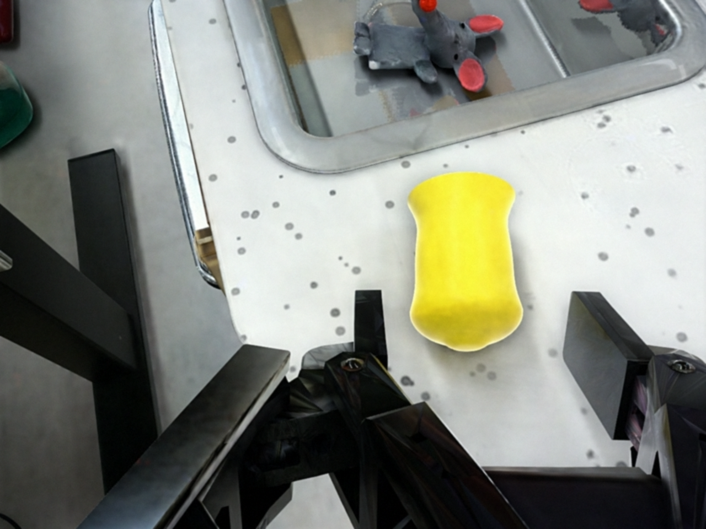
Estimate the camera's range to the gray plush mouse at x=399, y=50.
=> Its depth is about 315 millimeters.
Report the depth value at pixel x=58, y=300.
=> The camera is 561 millimeters from pixel x=58, y=300.
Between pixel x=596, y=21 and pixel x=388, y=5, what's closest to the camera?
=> Pixel x=596, y=21 is nearer the lens.
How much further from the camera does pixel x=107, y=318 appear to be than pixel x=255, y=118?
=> The gap is 451 millimeters.
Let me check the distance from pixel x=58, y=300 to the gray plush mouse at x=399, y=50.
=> Roughly 414 millimeters in a straight line.
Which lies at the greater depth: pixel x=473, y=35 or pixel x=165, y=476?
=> Pixel x=473, y=35 sits farther back.
